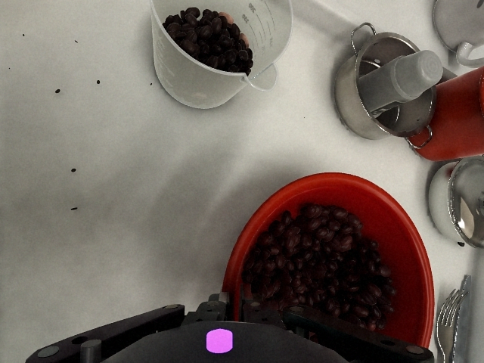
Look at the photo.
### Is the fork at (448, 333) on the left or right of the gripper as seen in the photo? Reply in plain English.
With the gripper as reference, the fork at (448, 333) sits to the right.

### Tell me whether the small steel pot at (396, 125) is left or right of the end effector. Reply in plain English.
To line up with the small steel pot at (396, 125), the gripper must shift right.

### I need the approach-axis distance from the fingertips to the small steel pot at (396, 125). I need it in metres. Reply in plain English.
Measured along the approach axis, the fingertips are short of the small steel pot at (396, 125) by 0.11 metres.

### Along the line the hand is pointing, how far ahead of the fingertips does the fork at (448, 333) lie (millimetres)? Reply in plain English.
For the fingertips to be even with the fork at (448, 333), the arm must advance 137 millimetres.

